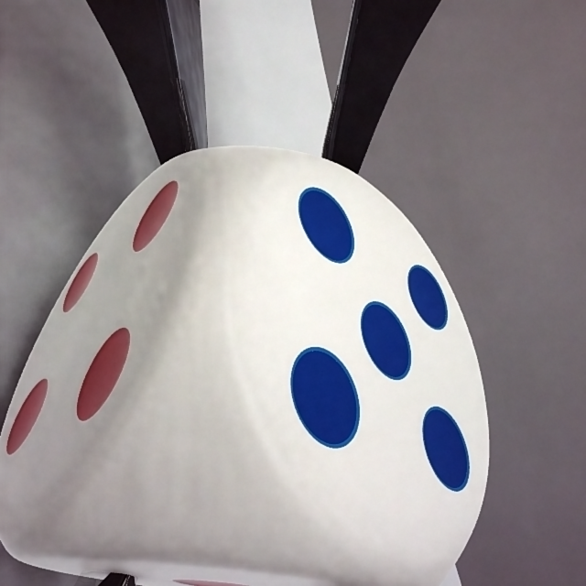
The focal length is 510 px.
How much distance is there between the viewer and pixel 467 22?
625mm

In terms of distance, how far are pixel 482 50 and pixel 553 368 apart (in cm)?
38.0

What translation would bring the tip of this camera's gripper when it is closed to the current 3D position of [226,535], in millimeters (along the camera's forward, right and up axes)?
(-31, 4, 26)

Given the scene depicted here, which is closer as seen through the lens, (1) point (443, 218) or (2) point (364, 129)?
(2) point (364, 129)

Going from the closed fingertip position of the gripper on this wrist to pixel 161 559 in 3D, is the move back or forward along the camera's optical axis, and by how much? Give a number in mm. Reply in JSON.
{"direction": "back", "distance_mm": 28}

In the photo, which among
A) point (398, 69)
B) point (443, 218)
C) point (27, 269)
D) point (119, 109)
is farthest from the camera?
point (443, 218)

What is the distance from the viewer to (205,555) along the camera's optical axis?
0.067 m

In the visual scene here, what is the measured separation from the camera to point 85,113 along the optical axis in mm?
182

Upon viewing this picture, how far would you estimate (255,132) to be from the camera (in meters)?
0.249

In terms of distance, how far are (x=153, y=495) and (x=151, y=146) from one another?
161 mm

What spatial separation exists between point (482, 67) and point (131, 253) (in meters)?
0.628

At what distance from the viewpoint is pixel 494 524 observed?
1.838 feet

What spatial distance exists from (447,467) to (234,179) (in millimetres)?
65

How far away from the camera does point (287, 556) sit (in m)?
0.068

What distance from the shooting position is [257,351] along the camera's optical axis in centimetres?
7.1

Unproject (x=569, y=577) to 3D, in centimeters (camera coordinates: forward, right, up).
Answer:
(50.5, 27.5, -28.3)

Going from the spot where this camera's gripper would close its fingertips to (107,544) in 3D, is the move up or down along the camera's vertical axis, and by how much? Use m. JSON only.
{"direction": "up", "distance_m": 0.023}

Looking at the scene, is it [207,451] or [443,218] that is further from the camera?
[443,218]

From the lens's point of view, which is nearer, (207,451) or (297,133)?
(207,451)

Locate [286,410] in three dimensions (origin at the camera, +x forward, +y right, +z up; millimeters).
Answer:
(71, -1, -16)

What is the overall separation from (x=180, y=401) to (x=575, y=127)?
58.7cm

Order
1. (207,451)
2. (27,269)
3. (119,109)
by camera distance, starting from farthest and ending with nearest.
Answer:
(119,109) > (27,269) > (207,451)

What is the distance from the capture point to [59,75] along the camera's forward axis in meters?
0.180

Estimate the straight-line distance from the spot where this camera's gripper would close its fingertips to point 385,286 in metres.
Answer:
0.067

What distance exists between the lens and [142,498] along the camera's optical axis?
67 millimetres

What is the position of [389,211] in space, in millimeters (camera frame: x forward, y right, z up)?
(115, 22, 19)

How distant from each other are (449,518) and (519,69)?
2.012ft
